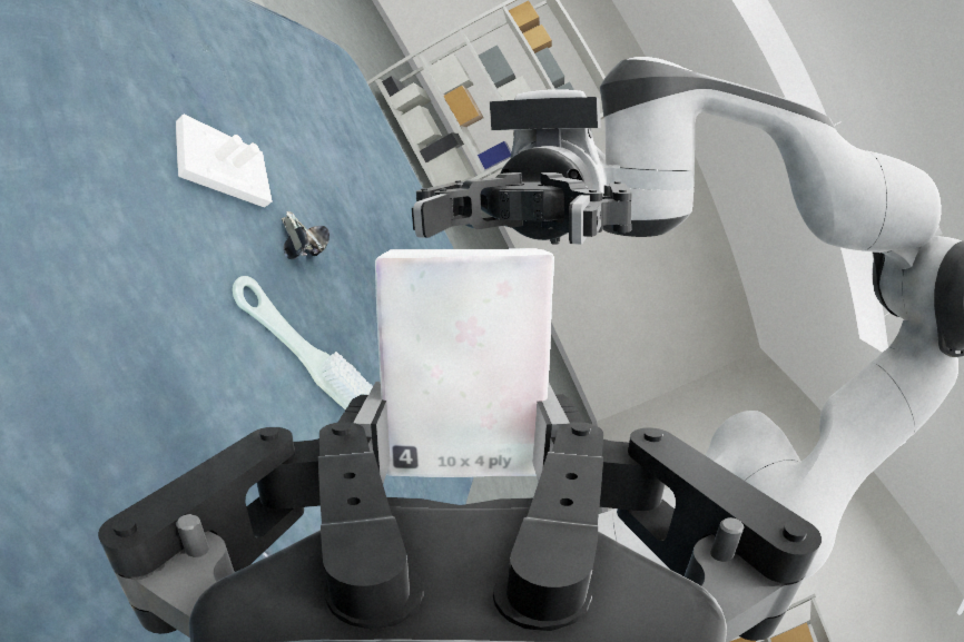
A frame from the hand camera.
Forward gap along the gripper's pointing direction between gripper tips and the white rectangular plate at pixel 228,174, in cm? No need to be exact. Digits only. 20
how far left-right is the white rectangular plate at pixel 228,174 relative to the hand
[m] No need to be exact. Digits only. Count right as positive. -0.19
